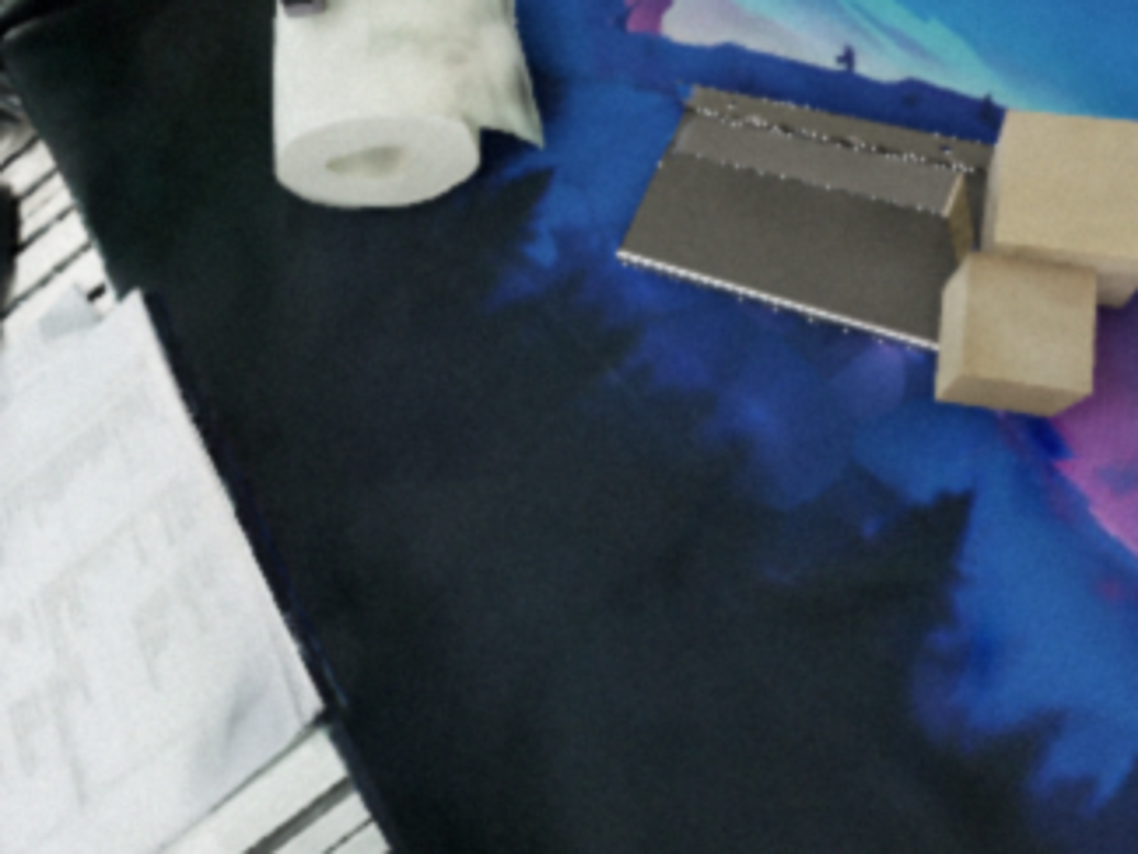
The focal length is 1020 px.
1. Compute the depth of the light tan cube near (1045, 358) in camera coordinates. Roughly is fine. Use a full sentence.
In this image, the depth of the light tan cube near (1045, 358) is roughly 15 inches.
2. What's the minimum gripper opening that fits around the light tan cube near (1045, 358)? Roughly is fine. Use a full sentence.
To fit around the light tan cube near (1045, 358), the fingers should spread 2 inches.
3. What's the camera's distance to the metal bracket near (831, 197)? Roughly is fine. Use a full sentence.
By my estimate, the metal bracket near (831, 197) is 20 inches from the camera.
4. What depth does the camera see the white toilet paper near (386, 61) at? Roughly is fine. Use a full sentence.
From the lens, the white toilet paper near (386, 61) is about 21 inches away.
